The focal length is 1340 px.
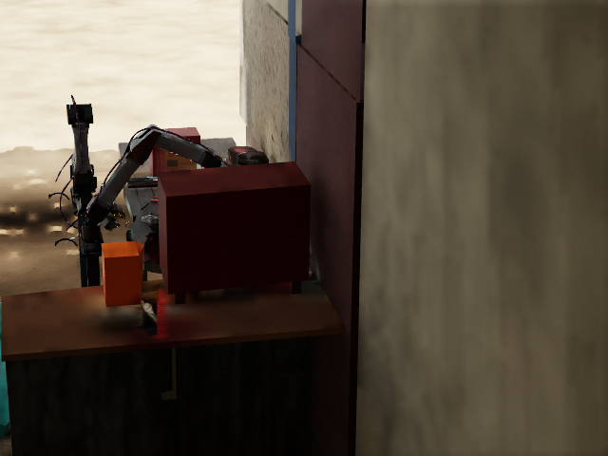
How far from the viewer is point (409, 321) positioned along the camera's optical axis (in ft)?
10.51

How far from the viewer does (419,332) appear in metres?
3.13

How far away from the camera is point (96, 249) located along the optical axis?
456.1 cm

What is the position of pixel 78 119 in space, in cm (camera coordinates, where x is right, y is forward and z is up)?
(-80.7, 480.6, 38.9)

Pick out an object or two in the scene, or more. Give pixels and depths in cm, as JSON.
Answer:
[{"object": "dark red box", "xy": [206, 228], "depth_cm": 384.9}, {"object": "orange container", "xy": [118, 279], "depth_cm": 388.0}]

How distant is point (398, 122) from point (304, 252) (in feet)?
2.80

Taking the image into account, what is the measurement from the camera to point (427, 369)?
308.7 cm

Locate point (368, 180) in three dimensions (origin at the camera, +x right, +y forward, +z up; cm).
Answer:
(16.8, 351.3, 12.5)

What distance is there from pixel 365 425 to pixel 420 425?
22.05 inches

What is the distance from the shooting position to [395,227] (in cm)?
327.6

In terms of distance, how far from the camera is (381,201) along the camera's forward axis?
3.39 m

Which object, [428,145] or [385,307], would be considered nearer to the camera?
[428,145]

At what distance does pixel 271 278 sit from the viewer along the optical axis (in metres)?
3.96

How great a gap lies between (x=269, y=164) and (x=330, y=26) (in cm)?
50.1

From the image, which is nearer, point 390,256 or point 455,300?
point 455,300

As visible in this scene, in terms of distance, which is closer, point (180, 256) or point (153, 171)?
point (180, 256)

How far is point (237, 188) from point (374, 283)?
22.33 inches

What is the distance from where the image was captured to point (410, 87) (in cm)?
307.3
